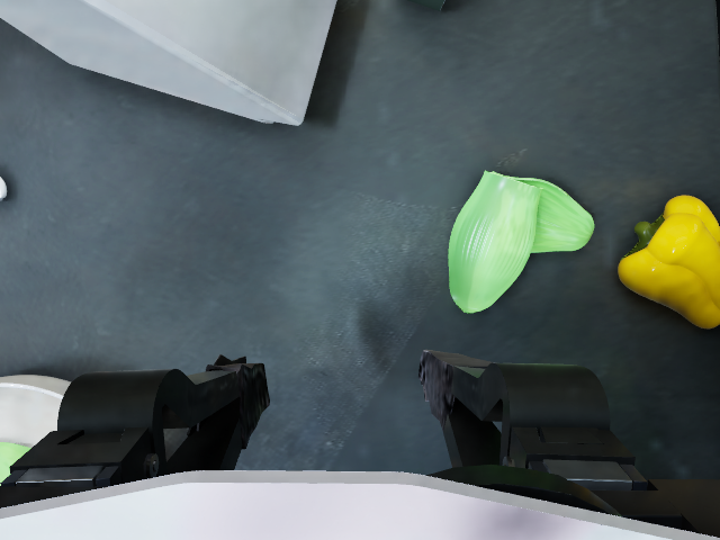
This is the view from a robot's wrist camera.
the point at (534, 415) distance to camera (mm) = 112
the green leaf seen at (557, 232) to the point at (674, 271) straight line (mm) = 51
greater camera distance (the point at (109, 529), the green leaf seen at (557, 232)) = green leaf seen at (557, 232)
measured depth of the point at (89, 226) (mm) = 248
